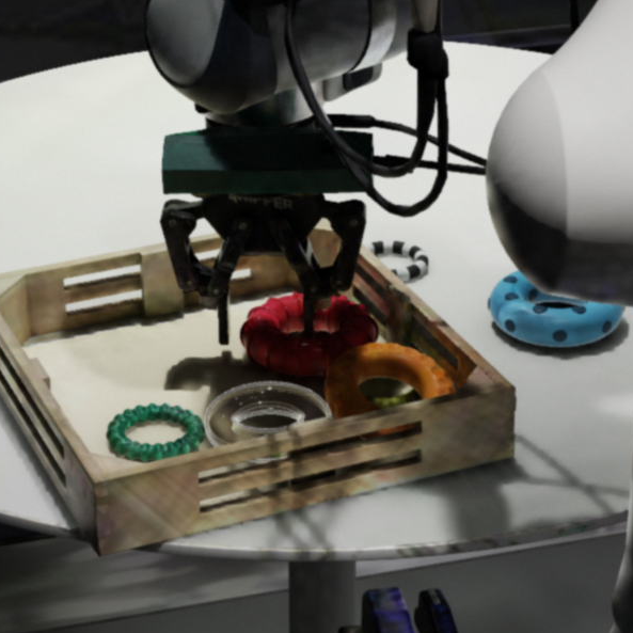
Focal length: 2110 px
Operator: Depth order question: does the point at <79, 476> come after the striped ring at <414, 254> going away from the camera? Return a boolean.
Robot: False
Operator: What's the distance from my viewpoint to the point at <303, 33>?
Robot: 1.24 m
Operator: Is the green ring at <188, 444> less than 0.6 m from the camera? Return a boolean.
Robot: False
